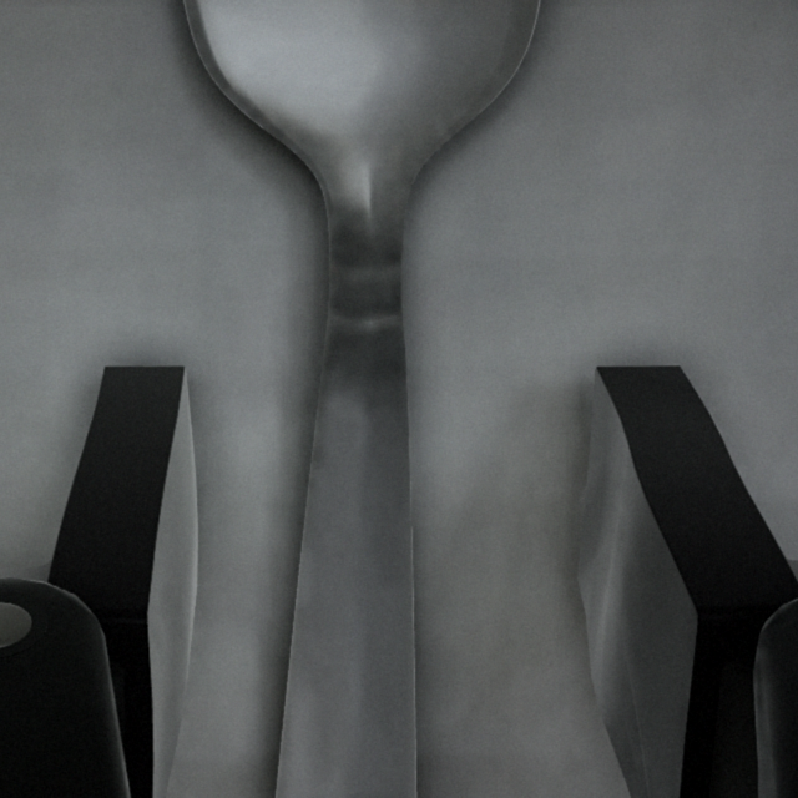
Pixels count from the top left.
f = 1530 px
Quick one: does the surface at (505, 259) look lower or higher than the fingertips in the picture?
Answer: Higher.
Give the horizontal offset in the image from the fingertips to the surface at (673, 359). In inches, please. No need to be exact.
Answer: right by 1
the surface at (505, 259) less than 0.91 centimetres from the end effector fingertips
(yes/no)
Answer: No.
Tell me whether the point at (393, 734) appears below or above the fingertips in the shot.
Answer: Below.
